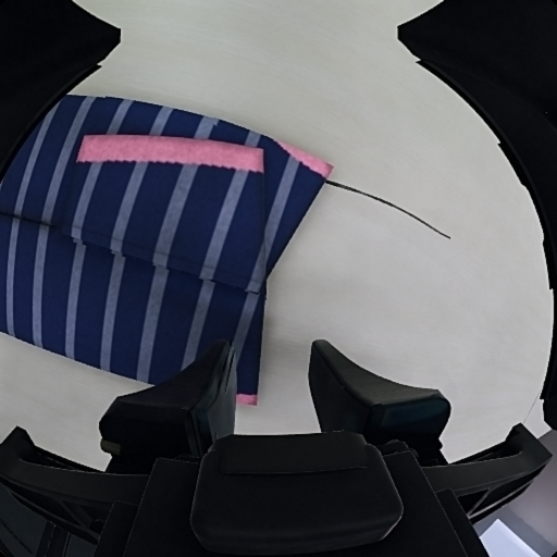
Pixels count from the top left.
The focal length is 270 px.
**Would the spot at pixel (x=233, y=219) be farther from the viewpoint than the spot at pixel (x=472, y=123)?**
no

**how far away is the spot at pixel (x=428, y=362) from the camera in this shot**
~22 cm

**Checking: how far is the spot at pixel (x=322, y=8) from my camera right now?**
~14 cm

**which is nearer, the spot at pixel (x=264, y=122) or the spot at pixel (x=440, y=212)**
the spot at pixel (x=264, y=122)

